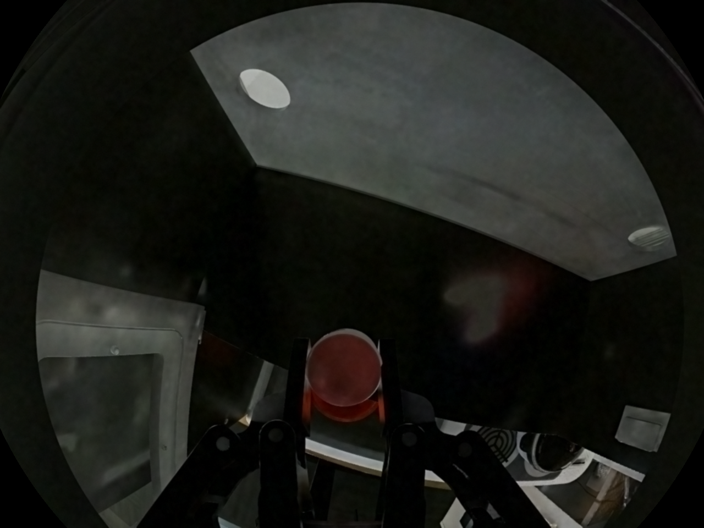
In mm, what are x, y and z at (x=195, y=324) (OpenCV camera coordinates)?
(-100, 39, 148)

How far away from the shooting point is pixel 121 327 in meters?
0.084

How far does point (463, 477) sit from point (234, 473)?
8.9 cm

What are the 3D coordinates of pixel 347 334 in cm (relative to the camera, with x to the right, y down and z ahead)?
(-0.2, 2.6, 9.6)

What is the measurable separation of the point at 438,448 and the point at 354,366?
0.042 m

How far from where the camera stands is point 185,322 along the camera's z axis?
0.137 meters

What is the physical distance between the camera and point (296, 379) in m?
0.092

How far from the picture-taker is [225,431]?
0.071 m

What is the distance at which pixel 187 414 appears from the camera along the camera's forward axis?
0.140 m

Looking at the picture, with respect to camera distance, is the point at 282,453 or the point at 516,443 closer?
the point at 282,453

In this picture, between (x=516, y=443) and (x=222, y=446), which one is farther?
(x=516, y=443)

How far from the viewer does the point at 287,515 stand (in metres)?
0.049

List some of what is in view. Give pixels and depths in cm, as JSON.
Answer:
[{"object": "white shaker", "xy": [345, 370], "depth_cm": 8.3}]

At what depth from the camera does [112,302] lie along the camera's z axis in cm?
8.1

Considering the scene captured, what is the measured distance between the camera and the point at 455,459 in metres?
0.064

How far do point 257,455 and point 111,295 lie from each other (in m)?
0.086

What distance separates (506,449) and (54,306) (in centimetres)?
51.0

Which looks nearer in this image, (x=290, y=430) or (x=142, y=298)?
(x=290, y=430)
